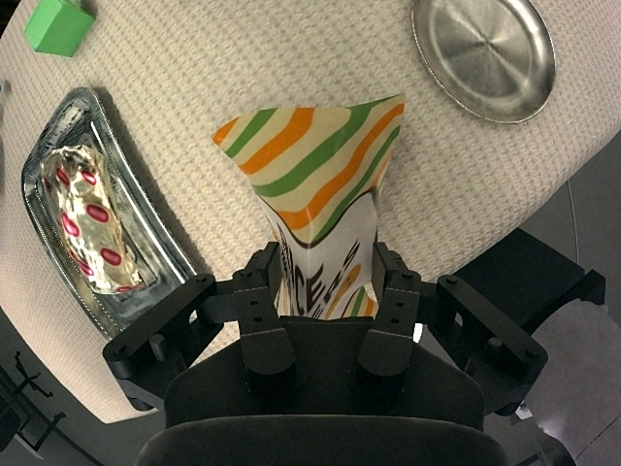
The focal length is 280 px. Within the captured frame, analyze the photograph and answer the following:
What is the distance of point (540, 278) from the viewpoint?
0.864 feet

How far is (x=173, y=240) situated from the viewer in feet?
0.684

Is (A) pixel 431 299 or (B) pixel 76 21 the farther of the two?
(B) pixel 76 21

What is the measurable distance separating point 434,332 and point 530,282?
0.915 ft

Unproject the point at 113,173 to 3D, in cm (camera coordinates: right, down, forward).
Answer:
(-18.1, -5.5, 20.8)

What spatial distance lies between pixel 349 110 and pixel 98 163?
7.83 inches

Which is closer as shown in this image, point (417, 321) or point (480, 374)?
point (480, 374)

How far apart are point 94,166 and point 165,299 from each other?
163 mm

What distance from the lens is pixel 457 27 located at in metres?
0.154

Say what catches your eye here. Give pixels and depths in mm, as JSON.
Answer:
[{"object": "green cube", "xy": [69, 28], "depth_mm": 139}, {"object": "wrapped snack", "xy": [104, 247], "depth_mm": 194}, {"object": "silver plate", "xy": [488, 58], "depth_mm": 160}]

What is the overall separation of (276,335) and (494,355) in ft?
0.214

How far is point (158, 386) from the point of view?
63 mm

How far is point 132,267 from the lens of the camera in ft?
0.708

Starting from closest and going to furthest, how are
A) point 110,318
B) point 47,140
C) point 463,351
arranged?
point 463,351 → point 47,140 → point 110,318

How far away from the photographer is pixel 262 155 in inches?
5.13

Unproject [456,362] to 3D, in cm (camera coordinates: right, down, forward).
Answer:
(5.6, 4.9, 8.9)

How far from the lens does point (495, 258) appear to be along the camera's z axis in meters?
0.352

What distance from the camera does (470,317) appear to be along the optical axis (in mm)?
83
